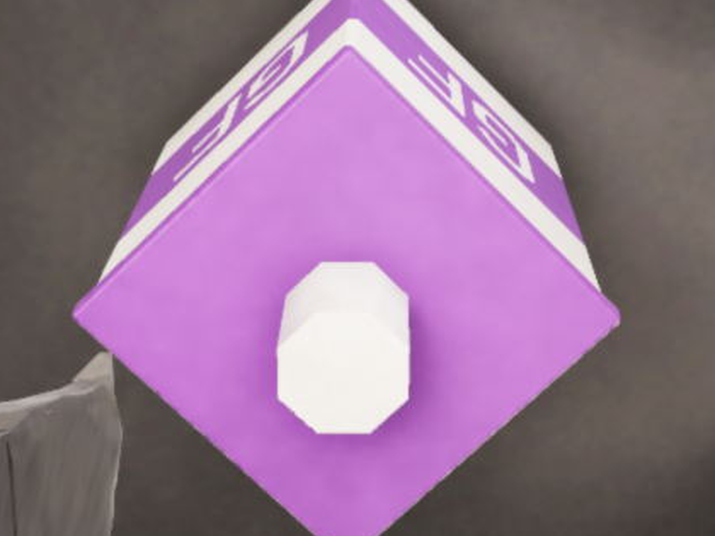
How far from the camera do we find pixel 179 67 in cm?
29.2

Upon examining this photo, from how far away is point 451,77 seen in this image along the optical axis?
0.261 metres

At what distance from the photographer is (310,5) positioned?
0.922 feet

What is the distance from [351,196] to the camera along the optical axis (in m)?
0.211

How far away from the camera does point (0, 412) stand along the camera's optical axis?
0.434ft

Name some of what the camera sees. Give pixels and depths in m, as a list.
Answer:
- purple white carton (353, 373): 0.200 m

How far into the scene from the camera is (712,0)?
286 millimetres

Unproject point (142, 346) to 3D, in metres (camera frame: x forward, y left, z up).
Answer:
(0.219, 0.028, -0.010)

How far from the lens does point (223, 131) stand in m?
0.244

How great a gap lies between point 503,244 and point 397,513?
0.041 m

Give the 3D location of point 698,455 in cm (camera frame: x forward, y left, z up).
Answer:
(31.6, -6.6, -3.6)

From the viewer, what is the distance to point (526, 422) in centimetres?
31.4
